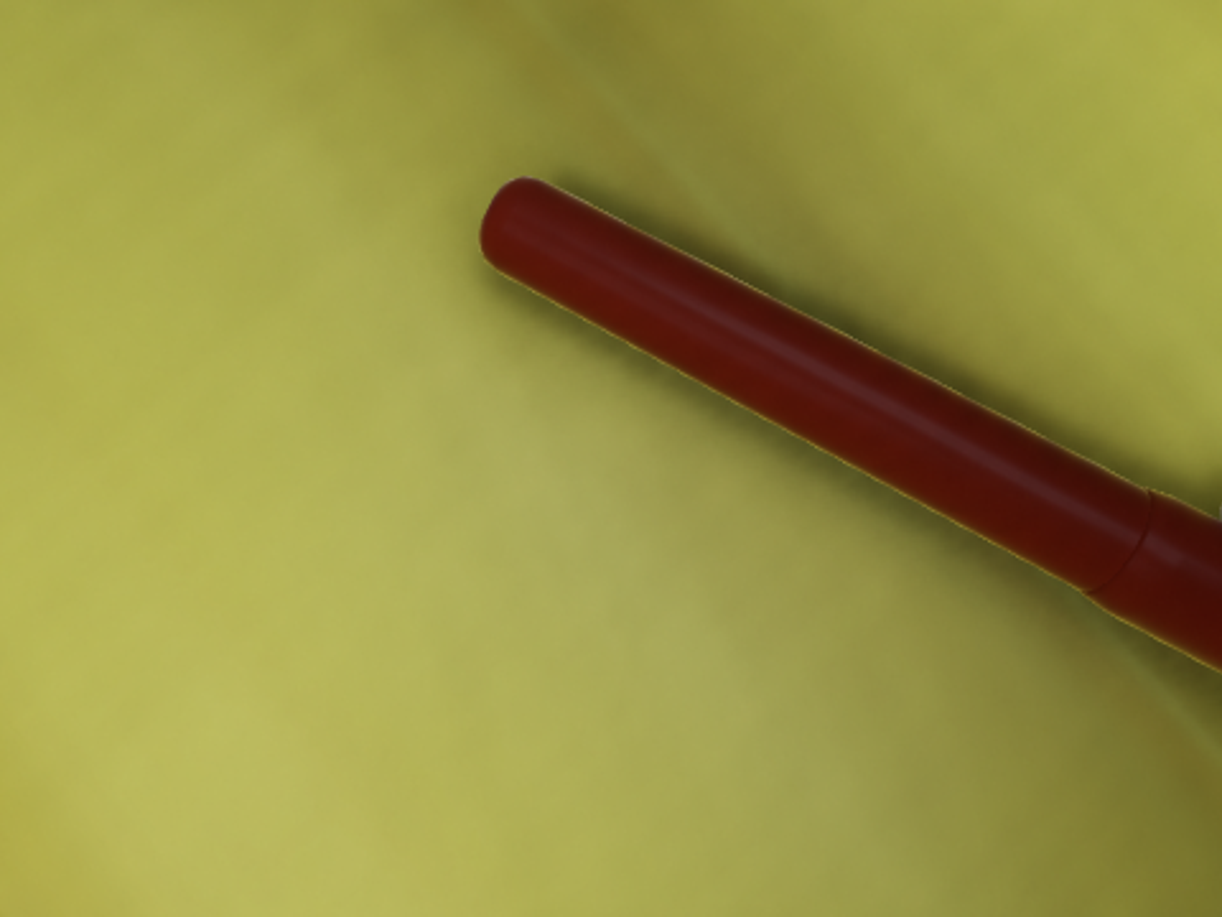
The longest measurement of the dark red fountain pen at pixel <625, 294> is around 8 centimetres.
The camera sees the dark red fountain pen at pixel <625, 294> at a depth of 10 centimetres.
